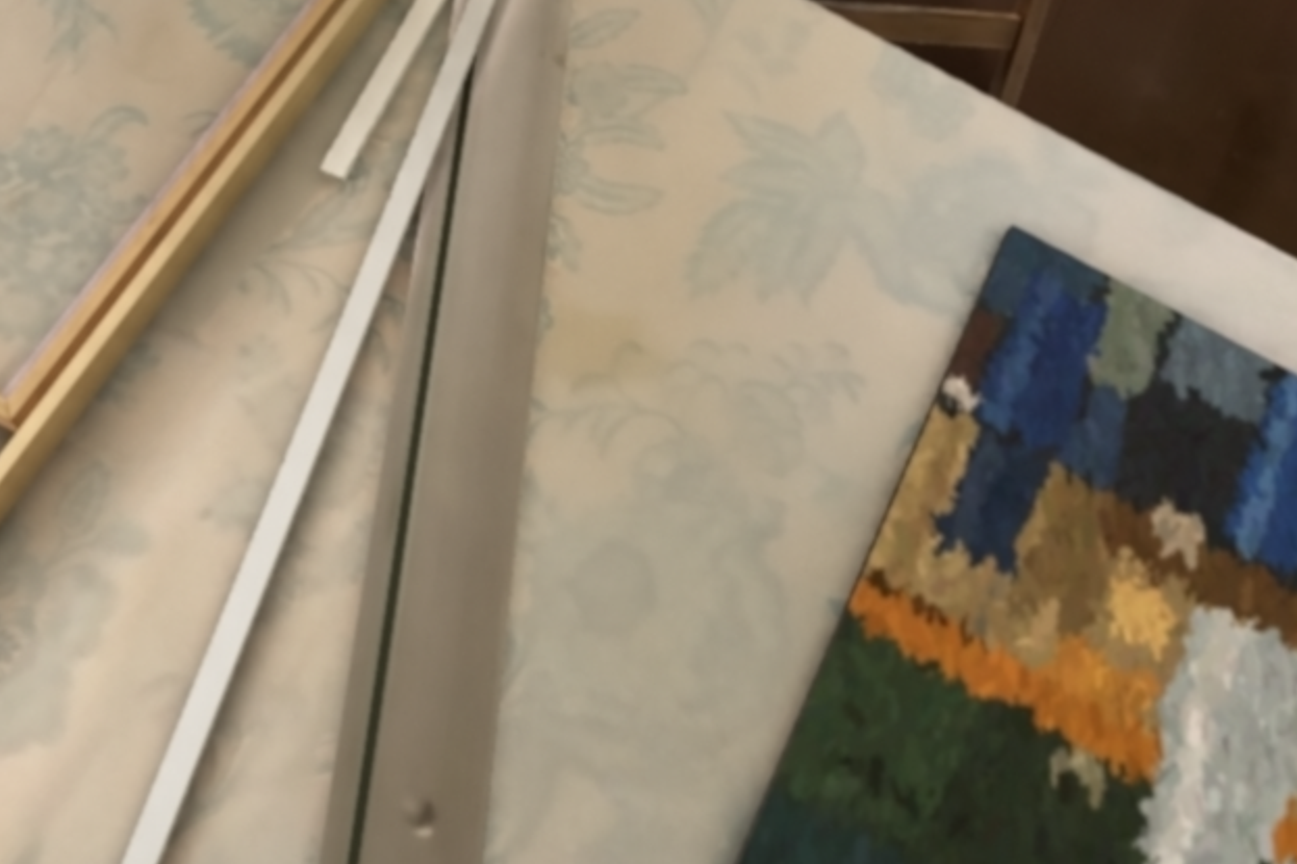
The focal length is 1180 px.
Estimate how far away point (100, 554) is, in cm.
42.5
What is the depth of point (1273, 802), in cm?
45.1
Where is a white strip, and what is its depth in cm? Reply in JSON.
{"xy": [396, 57], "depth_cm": 52.3}
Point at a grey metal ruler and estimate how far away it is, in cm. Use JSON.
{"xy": [450, 648], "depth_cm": 42.8}
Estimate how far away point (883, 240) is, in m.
0.532
